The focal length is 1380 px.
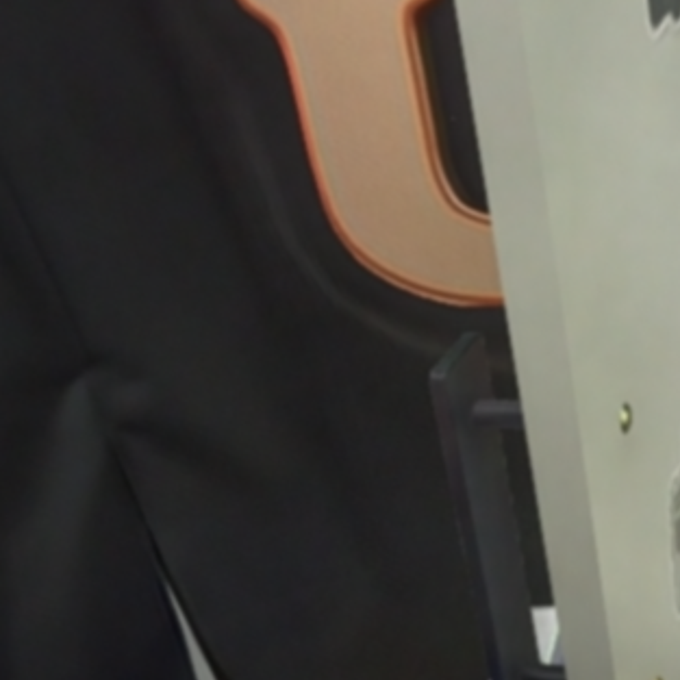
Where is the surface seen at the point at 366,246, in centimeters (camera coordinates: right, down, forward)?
(2.2, -7.4, 112.9)

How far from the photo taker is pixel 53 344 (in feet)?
4.078

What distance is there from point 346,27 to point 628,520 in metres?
0.721

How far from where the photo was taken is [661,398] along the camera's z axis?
40.7 cm

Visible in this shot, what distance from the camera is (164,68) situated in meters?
1.207

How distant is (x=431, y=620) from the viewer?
1391mm

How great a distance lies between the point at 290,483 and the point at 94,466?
0.604ft

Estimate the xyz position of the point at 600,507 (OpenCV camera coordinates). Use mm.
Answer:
(68, 44, 355)

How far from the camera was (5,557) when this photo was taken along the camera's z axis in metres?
1.218

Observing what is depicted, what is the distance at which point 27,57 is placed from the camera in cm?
119.7

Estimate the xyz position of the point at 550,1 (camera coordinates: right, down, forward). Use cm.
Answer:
(4.8, -7.6, 31.9)

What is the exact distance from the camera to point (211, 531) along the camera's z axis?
1316 mm

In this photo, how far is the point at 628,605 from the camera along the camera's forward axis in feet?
1.245

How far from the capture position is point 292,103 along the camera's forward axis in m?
1.105
